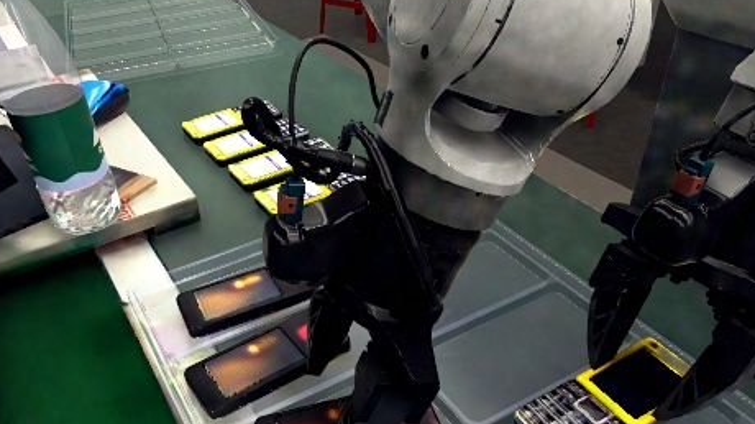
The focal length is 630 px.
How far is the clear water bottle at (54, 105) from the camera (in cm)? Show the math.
Physical size ≈ 6.6 cm
Edges: (11, 125), (83, 93)
Size in pixels = √((83 - 11)² + (125 - 93)²) = 79 px
Distance from the camera = focal length × physical size / size in pixels = 630 × 6.6 / 79 = 52.6 cm
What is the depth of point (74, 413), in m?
0.499
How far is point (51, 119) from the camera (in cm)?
53.6
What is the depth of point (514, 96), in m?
0.285
